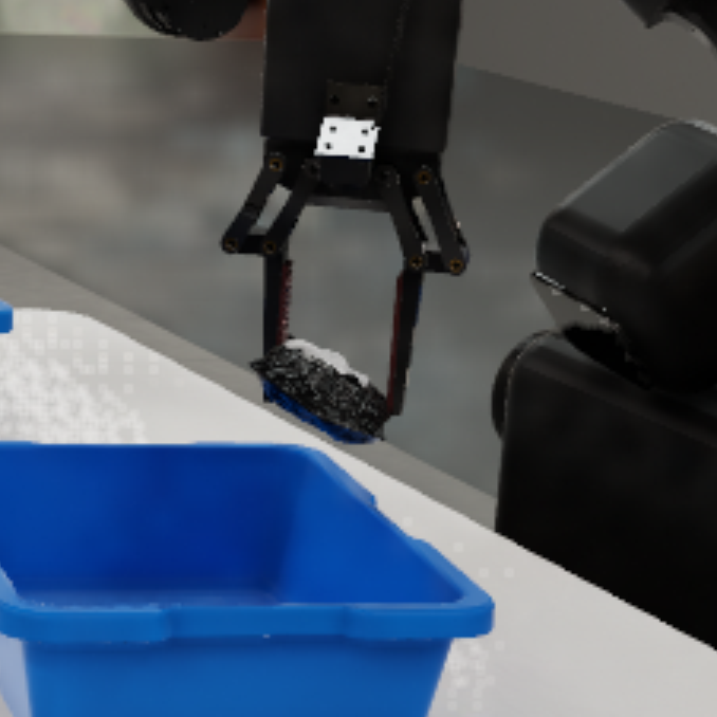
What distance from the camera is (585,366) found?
1.887 m

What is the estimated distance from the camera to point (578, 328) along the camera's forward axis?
182.9cm

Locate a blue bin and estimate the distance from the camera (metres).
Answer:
(103, 632), 1.238 metres

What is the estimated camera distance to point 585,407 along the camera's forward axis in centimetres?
186.4

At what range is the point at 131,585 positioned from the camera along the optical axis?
1.535 metres

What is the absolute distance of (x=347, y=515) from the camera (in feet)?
4.839

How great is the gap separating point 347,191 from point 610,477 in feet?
1.565

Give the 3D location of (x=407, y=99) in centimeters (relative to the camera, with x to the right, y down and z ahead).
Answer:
(2.4, -12.6, 142.5)

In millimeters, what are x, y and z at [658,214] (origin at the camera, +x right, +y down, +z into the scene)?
(181, -87, 1762)

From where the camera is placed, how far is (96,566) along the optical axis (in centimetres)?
153.2

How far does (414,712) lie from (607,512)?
0.547 meters

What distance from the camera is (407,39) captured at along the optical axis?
1.418 m

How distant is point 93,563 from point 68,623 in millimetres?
299

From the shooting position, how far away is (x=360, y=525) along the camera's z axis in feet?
4.774

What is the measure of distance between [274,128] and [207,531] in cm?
23.9
